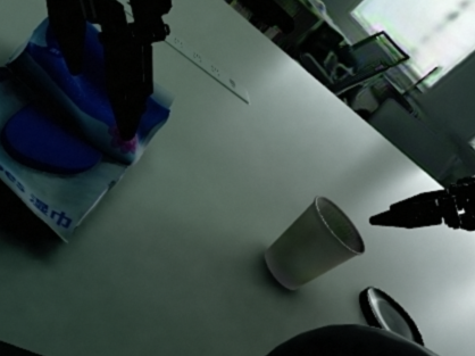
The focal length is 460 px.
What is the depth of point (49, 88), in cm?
38.1
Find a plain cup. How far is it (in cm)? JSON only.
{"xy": [319, 233], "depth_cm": 45.9}
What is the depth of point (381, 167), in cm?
126.0
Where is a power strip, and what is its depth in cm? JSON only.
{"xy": [209, 65], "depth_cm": 82.9}
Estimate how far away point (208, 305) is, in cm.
38.9
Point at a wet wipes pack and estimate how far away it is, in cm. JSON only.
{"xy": [30, 166], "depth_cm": 34.5}
